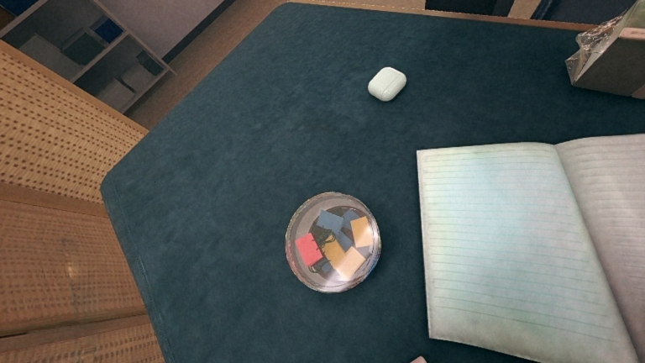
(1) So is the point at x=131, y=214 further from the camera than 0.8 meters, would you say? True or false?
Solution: false
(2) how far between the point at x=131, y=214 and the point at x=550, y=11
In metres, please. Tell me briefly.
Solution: The real-world distance between the point at x=131, y=214 and the point at x=550, y=11 is approximately 0.942 meters.
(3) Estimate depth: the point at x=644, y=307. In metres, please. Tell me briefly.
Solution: The point at x=644, y=307 appears at a camera distance of 0.154 meters.
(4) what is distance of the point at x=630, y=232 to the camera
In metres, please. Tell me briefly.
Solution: From the viewpoint of this photo, the point at x=630, y=232 is 0.171 meters away.
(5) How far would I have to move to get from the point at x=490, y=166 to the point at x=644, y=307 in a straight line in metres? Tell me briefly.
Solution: Between the point at x=490, y=166 and the point at x=644, y=307, the distance is 0.148 meters.
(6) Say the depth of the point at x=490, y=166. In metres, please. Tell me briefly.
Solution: The point at x=490, y=166 lies at roughly 0.230 meters from the camera.
